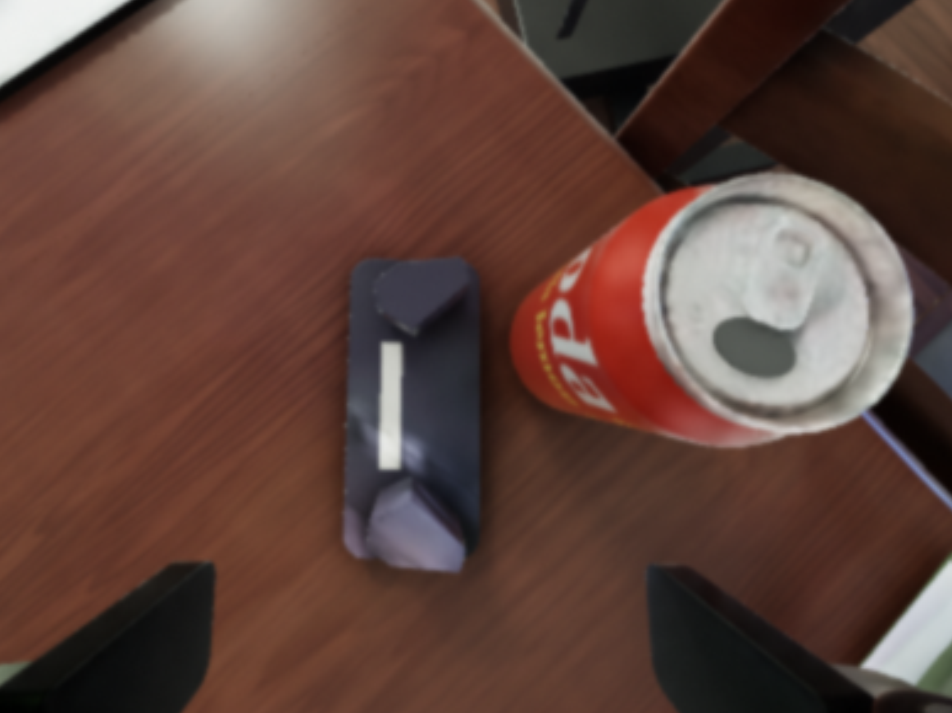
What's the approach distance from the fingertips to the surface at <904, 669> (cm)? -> 8.8 cm more.
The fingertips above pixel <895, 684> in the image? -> Yes.
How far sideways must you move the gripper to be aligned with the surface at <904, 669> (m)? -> It comes to 0.198 m right.
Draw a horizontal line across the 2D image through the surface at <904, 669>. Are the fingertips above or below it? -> The fingertips appear above the surface at <904, 669> in the 2D image.
